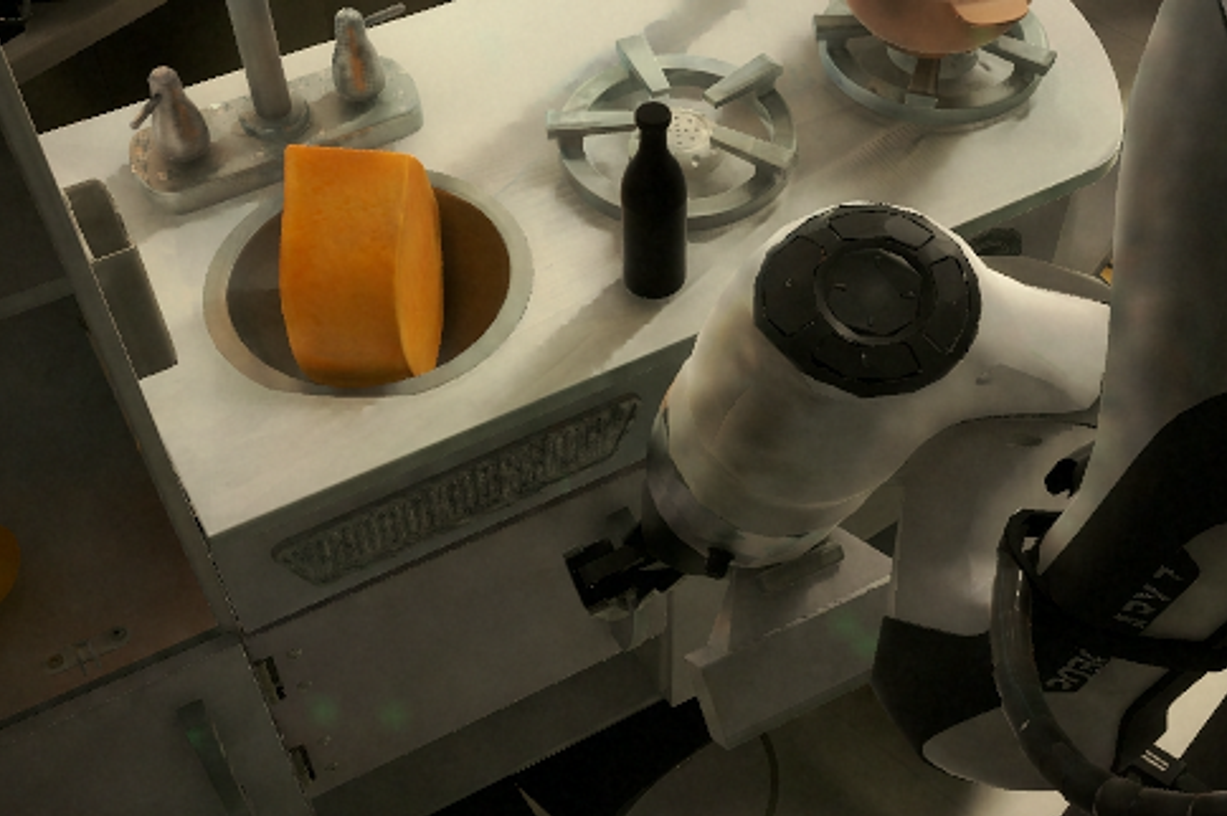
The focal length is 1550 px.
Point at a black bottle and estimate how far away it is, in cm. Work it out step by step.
Location: (652, 165)
Edge pixels: (621, 200), (686, 200)
Span in pixels = 686 − 621 = 65 px
Physical span ≈ 3.1 cm
Depth = focal length × physical span / span in pixels = 1550 × 3.1 / 65 = 73.9 cm
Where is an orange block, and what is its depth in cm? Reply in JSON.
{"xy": [363, 297], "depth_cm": 72.6}
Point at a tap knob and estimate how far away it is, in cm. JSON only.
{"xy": [356, 49], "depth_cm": 81.9}
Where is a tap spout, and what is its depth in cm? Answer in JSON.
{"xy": [267, 92], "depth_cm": 80.9}
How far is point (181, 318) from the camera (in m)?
0.766
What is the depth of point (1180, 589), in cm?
40.1
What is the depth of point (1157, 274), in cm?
36.1
